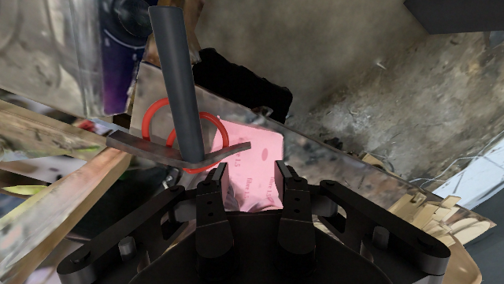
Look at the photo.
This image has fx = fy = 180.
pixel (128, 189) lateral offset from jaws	Left by 18 centimeters.
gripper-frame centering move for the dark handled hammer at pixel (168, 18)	Left by 7 centimeters, up by 13 centimeters.
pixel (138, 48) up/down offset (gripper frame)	Up by 12 centimeters.
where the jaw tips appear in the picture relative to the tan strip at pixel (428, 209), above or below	Above.
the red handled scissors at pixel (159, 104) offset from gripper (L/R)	Left by 11 centimeters.
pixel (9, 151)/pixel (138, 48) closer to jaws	Pixel (138, 48).
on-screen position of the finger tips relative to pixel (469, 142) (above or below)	Below.
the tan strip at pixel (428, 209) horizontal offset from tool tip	Right by 28 centimeters.
